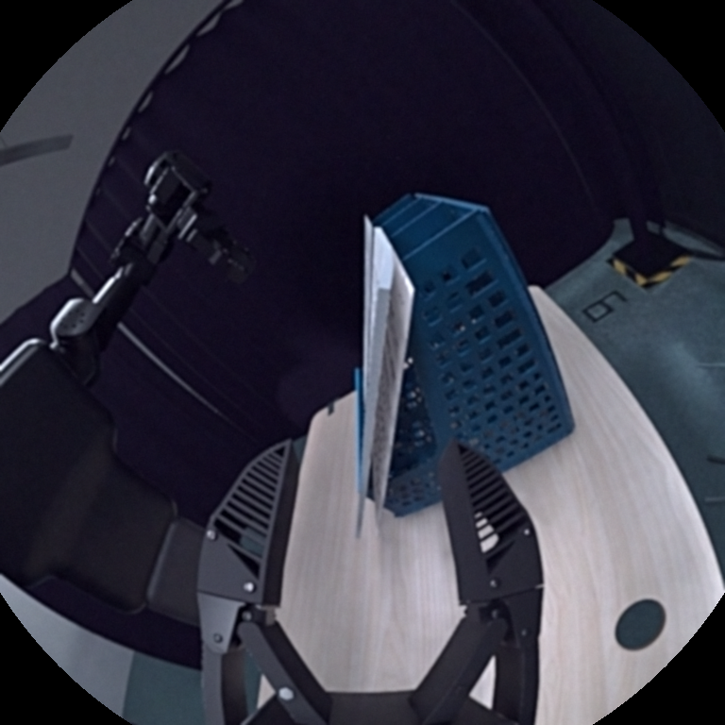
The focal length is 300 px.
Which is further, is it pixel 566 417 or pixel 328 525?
pixel 328 525

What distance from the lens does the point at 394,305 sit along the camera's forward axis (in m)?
0.176

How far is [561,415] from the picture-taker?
261mm

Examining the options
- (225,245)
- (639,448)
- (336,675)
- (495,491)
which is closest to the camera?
(495,491)

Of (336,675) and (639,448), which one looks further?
(336,675)

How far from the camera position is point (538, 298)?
45.9 cm

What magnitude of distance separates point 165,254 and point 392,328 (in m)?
0.564

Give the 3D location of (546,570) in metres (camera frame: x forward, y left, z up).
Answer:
(0.199, -0.179, -0.203)

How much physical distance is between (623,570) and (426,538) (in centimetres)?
23.8

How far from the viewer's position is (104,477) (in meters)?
0.293

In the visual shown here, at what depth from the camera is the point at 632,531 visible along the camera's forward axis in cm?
16.0

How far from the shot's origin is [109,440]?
326 millimetres

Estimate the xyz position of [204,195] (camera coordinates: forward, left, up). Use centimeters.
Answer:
(42.4, 28.6, 30.1)

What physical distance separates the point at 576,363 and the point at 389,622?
409mm

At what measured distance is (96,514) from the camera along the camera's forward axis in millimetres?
256

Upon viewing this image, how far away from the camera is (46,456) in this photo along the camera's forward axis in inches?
8.42

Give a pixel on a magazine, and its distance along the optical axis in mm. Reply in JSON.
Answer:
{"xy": [396, 330], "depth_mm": 164}

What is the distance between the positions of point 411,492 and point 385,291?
11.06 inches
